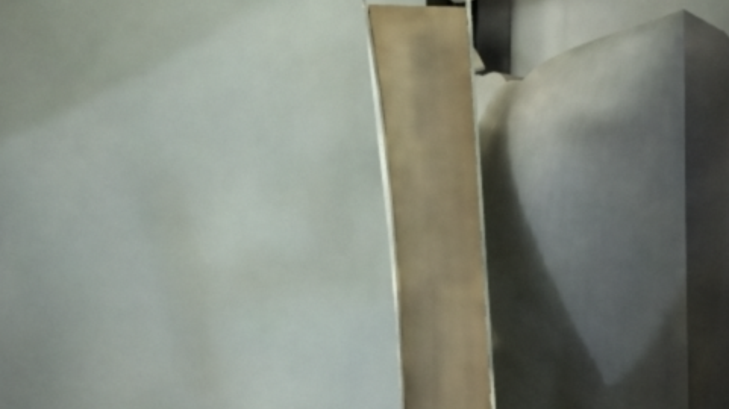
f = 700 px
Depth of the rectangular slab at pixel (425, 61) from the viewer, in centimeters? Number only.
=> 17.7
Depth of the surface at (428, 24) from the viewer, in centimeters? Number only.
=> 18.3
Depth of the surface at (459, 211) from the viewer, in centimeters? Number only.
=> 15.7
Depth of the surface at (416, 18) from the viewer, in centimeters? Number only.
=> 18.4
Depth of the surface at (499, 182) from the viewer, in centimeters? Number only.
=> 17.3
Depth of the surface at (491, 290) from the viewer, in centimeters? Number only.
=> 18.5
